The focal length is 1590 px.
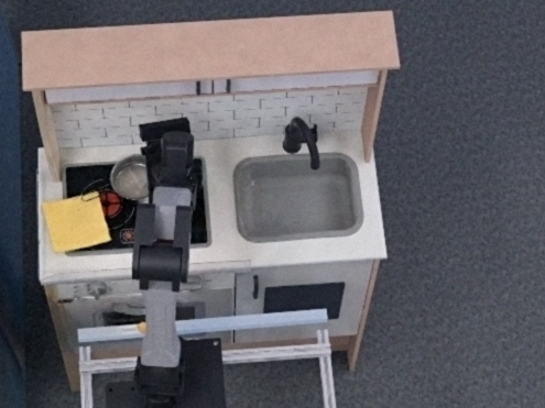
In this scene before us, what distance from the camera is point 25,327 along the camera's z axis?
3677 mm

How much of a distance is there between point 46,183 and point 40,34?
43.9 centimetres

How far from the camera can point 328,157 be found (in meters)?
3.122

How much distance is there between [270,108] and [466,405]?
0.978m

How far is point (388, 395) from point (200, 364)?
84.9cm

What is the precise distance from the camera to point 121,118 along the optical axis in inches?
119.22

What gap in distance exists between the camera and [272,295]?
3181 millimetres

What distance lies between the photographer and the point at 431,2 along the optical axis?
4.090 m

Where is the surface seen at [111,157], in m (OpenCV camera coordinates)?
(-0.314, -0.090, 3.111)

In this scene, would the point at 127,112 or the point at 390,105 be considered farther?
the point at 390,105

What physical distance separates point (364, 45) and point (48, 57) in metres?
0.540

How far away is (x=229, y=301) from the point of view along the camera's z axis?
3.191 metres

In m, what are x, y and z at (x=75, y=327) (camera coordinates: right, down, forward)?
(-0.401, 0.251, 3.243)

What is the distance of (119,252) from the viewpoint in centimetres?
302.2

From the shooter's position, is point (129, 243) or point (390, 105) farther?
point (390, 105)

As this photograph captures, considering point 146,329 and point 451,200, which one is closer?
point 146,329

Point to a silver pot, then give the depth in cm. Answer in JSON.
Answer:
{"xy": [123, 173], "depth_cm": 309.1}

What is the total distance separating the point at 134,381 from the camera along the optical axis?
2.885 m
